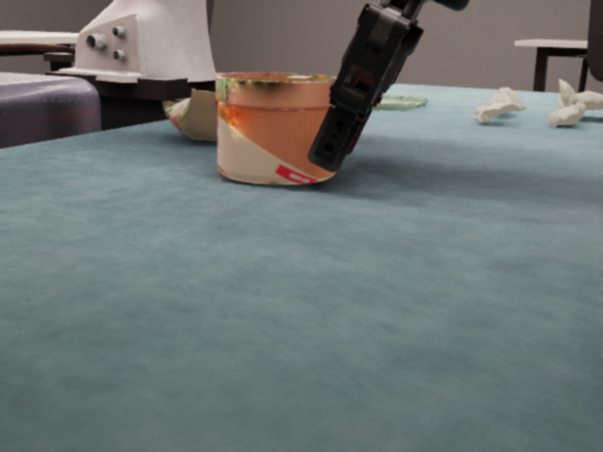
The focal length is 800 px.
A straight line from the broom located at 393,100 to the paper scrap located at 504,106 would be 7.3 inches long.
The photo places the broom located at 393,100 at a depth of 39.4 inches.
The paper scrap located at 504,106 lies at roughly 33.3 inches from the camera.
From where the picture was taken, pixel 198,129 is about 26.8 inches away.
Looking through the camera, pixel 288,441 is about 8.2 inches away.
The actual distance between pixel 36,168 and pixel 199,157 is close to 4.8 inches.
